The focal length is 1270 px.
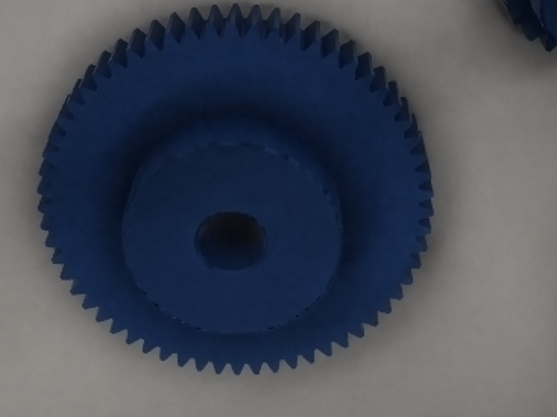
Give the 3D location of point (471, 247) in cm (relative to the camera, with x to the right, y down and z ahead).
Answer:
(3.3, 0.7, 21.6)

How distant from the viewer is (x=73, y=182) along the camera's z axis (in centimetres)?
20.0

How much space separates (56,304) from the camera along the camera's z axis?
0.727ft

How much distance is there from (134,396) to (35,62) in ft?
0.213

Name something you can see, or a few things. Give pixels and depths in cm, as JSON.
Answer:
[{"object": "large blue gear", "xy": [355, 166], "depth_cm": 19.8}]

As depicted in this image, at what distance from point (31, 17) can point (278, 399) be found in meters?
0.081

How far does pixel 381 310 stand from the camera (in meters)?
0.210

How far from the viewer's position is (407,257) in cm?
20.5

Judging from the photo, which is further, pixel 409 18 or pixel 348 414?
pixel 348 414

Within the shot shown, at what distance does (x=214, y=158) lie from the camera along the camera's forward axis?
18.6cm

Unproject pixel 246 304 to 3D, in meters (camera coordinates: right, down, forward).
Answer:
(-0.005, 0.015, 0.197)

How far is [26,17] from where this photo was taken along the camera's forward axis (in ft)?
0.651

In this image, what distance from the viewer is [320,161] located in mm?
196

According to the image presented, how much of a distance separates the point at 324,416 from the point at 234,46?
0.250ft

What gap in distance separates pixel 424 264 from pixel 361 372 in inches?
0.95

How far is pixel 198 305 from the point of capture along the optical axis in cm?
19.7
